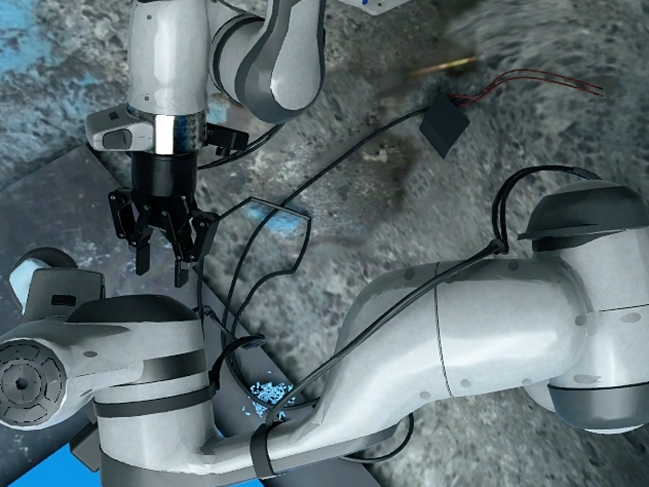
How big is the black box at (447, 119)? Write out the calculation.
Real span ≈ 7.1 cm
Edge pixels: (427, 140), (458, 109)
Apparent span = sqrt((458 - 427)^2 + (140 - 109)^2) = 44 px
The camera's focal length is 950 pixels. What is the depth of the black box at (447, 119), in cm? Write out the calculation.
Distance from the camera = focal length * real span / apparent span = 950 * 7.1 / 44 = 153.3 cm
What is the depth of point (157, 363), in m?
0.770
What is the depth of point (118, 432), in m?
0.772
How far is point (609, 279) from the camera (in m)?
0.772
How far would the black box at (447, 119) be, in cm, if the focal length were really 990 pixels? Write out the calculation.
Distance from the camera = focal length * real span / apparent span = 990 * 7.1 / 44 = 159.8 cm
